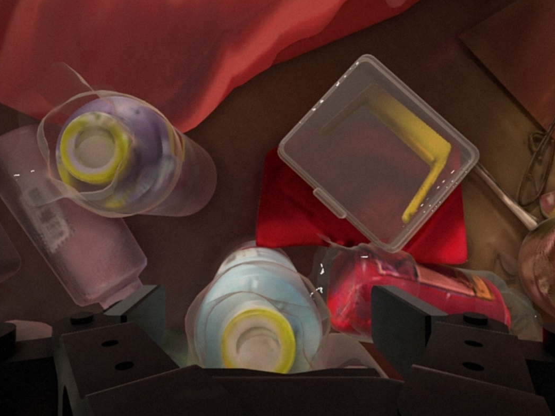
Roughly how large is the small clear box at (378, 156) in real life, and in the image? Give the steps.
Real size ≈ 8.8 cm
Edges: (317, 102), (436, 208)
Size in the image = √((436 - 317)² + (208 - 102)²) = 159 px
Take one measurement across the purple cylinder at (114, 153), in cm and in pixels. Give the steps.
Real size ≈ 4.7 cm
Edges: (104, 216), (125, 94)
Size in the image = √((125 - 104)² + (216 - 94)²) = 124 px
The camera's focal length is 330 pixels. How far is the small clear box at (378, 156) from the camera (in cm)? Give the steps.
Depth = focal length · real size / size in the image = 330 · 8.8 / 159 = 18.3 cm
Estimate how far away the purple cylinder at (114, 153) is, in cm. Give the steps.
Depth = focal length · real size / size in the image = 330 · 4.7 / 124 = 12.5 cm
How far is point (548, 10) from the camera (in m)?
0.236
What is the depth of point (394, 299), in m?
0.102
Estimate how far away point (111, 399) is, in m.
0.032
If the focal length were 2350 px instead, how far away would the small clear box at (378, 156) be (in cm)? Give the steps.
Depth = focal length · real size / size in the image = 2350 · 8.8 / 159 = 130.1 cm
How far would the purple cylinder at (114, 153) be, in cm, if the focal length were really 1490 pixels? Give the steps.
Depth = focal length · real size / size in the image = 1490 · 4.7 / 124 = 56.5 cm
